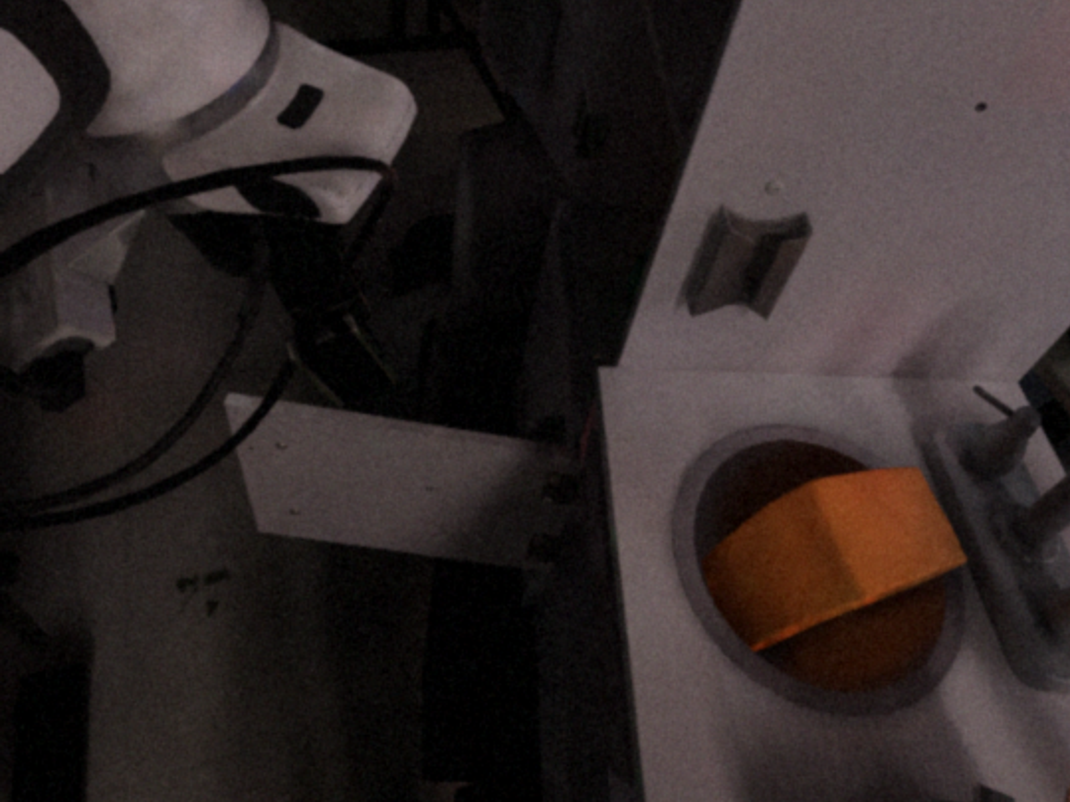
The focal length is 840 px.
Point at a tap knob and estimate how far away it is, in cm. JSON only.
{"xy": [995, 442], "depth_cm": 48.6}
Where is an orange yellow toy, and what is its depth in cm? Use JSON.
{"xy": [892, 511], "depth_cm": 42.8}
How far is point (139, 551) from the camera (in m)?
1.216
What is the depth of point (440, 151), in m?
1.931
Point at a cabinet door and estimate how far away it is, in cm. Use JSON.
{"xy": [373, 501], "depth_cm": 63.2}
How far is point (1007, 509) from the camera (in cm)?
47.9
